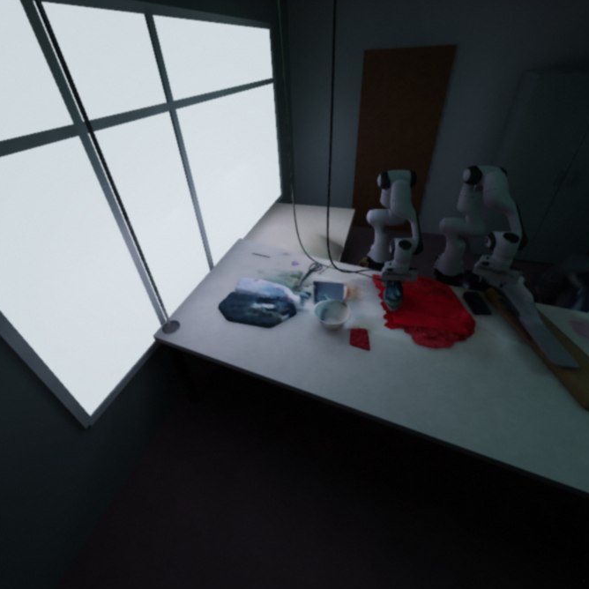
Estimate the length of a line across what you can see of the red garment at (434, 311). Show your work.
Actual span ≈ 49.0 cm
Edge pixels: (383, 314), (466, 310)
Span in the image = √((466 − 383)² + (314 − 310)²) = 83 px
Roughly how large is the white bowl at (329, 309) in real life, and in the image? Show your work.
Actual span ≈ 16.7 cm
Edge pixels: (321, 301), (342, 322)
Span in the image = √((342 − 321)² + (322 − 301)²) = 30 px
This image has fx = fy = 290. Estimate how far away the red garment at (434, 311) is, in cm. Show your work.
Distance from the camera = focal length × actual span / span in the image = 290 × 49.0 / 83 = 171.2 cm
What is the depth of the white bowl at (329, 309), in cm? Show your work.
Distance from the camera = focal length × actual span / span in the image = 290 × 16.7 / 30 = 161.4 cm
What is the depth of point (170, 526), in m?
1.568
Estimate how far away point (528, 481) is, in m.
1.651
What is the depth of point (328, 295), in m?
1.884
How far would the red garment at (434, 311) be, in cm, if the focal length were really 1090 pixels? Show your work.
Distance from the camera = focal length × actual span / span in the image = 1090 × 49.0 / 83 = 643.5 cm
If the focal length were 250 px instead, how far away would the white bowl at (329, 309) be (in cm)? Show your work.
Distance from the camera = focal length × actual span / span in the image = 250 × 16.7 / 30 = 139.2 cm
